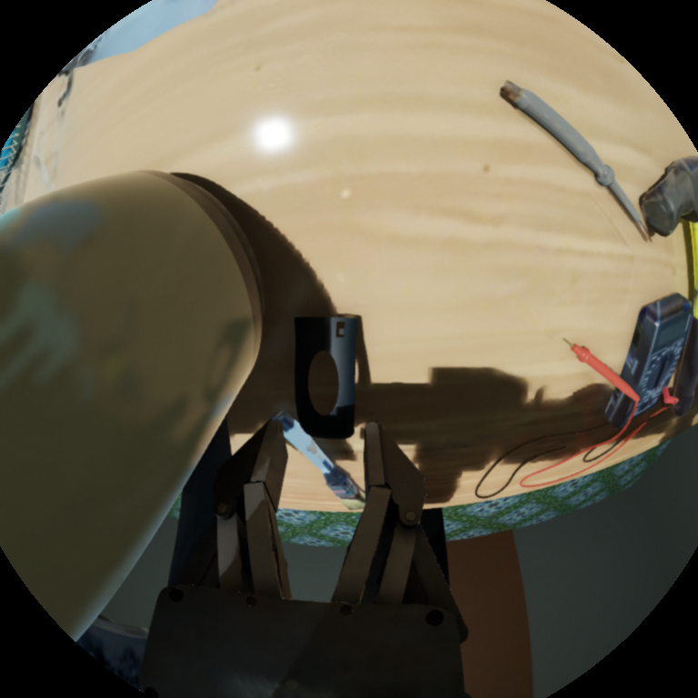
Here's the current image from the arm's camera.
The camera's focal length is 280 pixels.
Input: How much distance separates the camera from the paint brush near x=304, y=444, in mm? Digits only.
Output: 203
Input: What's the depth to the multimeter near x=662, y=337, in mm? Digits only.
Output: 107
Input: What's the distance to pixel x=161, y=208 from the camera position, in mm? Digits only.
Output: 71
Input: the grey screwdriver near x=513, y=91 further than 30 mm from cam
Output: yep
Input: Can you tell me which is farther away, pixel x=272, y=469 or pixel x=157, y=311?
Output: pixel x=272, y=469
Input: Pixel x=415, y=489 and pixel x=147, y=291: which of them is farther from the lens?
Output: pixel x=415, y=489
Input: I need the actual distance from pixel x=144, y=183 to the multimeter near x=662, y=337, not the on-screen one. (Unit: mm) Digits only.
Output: 316
